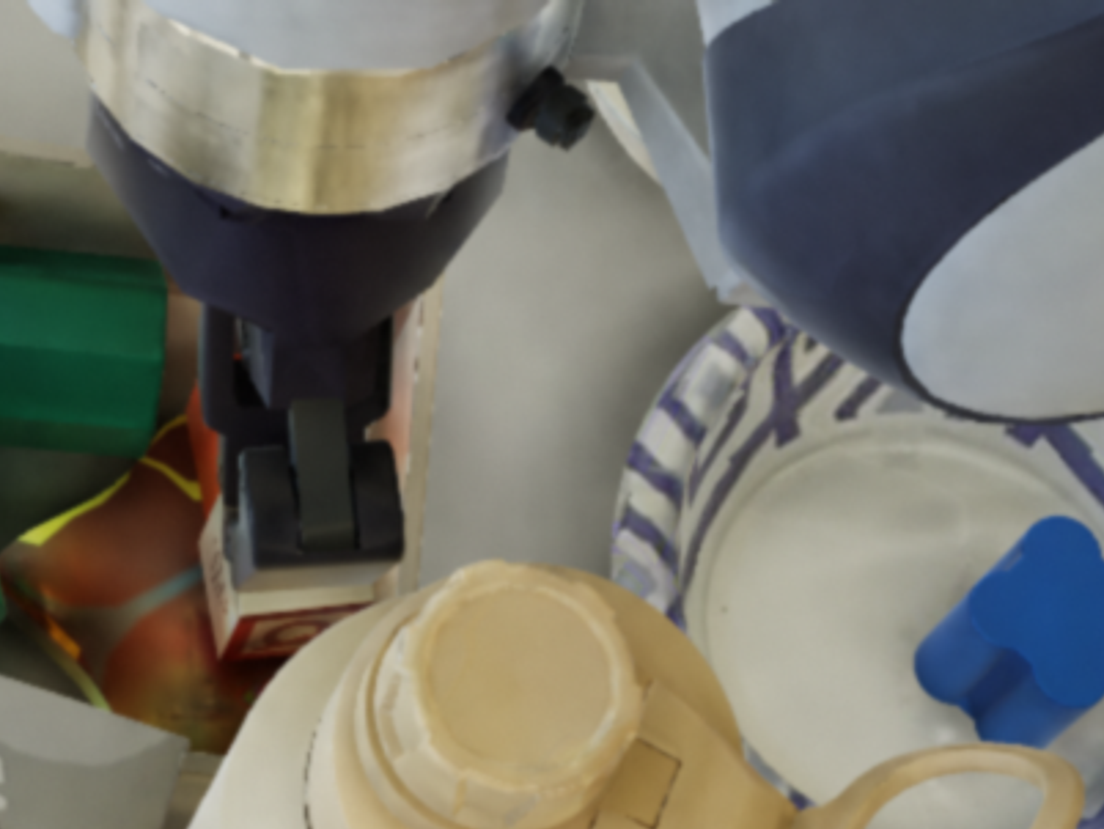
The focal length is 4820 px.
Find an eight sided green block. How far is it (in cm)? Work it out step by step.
Position in the image: (97, 352)
Endpoints: (55, 449), (73, 252)
Apparent size = √((73 - 55)² + (449 - 252)²) = 198 px
Real size ≈ 4.1 cm
Depth = focal length × real size / apparent size = 4820 × 4.1 / 198 = 99.8 cm
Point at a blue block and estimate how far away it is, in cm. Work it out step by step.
Position in the image: (1014, 638)
Endpoints: (978, 581), (1100, 699)
Apparent size = √((1100 - 978)² + (699 - 581)²) = 170 px
Real size ≈ 3.5 cm
Depth = focal length × real size / apparent size = 4820 × 3.5 / 170 = 99.2 cm
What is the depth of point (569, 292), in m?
1.063
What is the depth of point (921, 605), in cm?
105.2
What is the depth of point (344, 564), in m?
0.849
